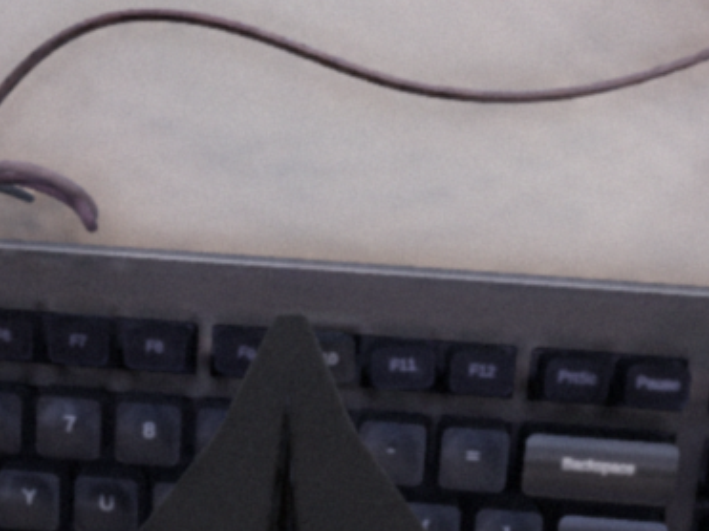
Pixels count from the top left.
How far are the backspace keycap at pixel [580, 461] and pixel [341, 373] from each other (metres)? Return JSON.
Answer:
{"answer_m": 0.059}
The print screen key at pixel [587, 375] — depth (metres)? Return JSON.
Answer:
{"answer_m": 0.126}
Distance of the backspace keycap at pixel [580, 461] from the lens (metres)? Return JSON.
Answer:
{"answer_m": 0.129}
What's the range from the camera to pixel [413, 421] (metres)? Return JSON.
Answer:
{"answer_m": 0.126}
